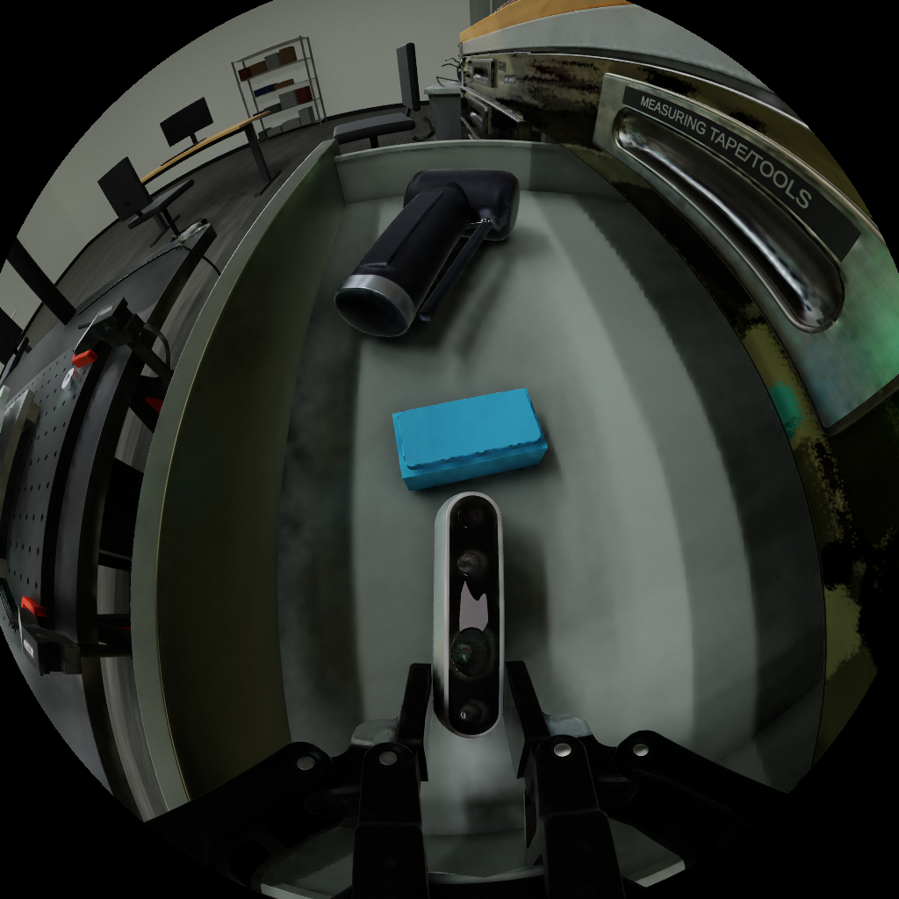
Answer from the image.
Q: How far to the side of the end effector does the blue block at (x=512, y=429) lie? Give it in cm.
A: 2.0 centimeters right
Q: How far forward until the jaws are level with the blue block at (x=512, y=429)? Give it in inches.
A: about 1.8 inches
